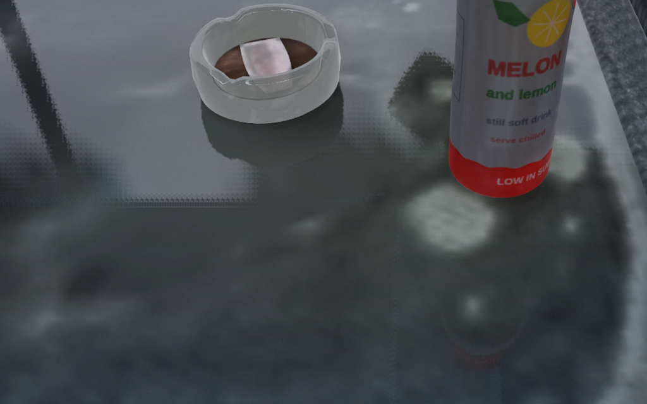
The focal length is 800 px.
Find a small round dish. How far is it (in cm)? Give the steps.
Pixel: (318, 68)
Opposite edges: (192, 75), (339, 51)
Apparent size = √((339 - 192)² + (75 - 51)²) = 149 px
Real size ≈ 10.2 cm
Depth = focal length · real size / apparent size = 800 · 10.2 / 149 = 54.8 cm
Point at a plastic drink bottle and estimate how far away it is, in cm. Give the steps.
Pixel: (502, 101)
Opposite edges: (451, 94), (560, 100)
Apparent size = √((560 - 451)² + (100 - 94)²) = 109 px
Real size ≈ 5.9 cm
Depth = focal length · real size / apparent size = 800 · 5.9 / 109 = 43.3 cm
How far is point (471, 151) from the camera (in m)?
0.454
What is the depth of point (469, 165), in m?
0.462
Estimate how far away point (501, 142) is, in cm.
44.0
